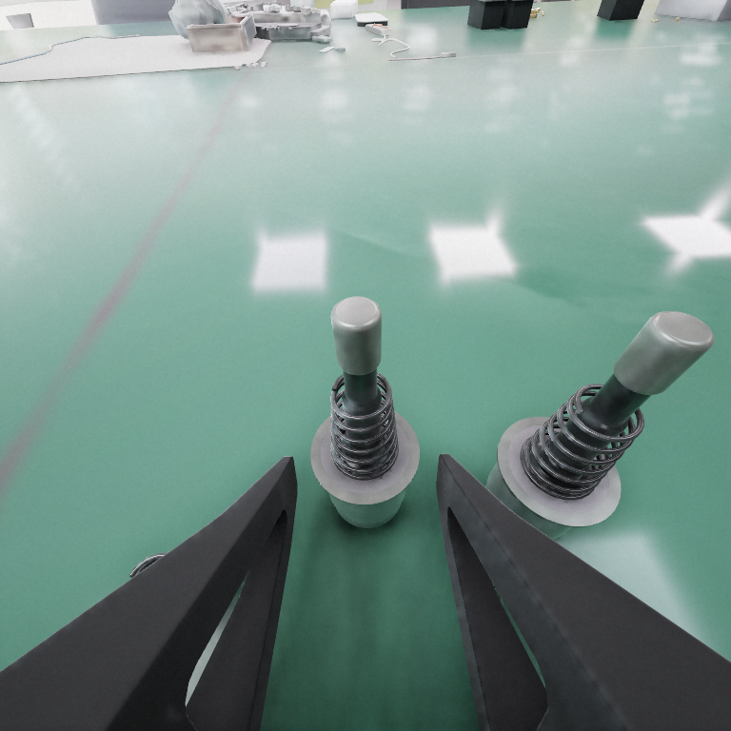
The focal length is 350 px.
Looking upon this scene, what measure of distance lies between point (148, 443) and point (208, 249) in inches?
5.56

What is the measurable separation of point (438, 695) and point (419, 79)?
2.183 feet

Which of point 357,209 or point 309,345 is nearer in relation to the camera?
point 309,345

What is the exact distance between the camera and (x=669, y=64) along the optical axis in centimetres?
53.3

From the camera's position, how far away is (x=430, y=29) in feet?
2.73

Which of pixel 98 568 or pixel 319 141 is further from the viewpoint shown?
pixel 319 141

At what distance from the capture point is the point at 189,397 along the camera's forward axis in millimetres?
152

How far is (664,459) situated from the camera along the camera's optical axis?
0.420 ft

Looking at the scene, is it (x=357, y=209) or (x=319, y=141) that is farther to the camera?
(x=319, y=141)

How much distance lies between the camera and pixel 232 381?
158mm

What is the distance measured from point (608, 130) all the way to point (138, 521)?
493 millimetres

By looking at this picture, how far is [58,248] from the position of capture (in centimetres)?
23.6

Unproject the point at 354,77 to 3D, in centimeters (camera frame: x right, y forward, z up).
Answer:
(-1.7, 53.5, 44.2)

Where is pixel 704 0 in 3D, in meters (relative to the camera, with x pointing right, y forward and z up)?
(0.775, 0.797, 0.834)

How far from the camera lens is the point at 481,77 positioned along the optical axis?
512mm

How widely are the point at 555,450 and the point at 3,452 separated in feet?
0.65

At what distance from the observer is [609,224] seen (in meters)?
0.24
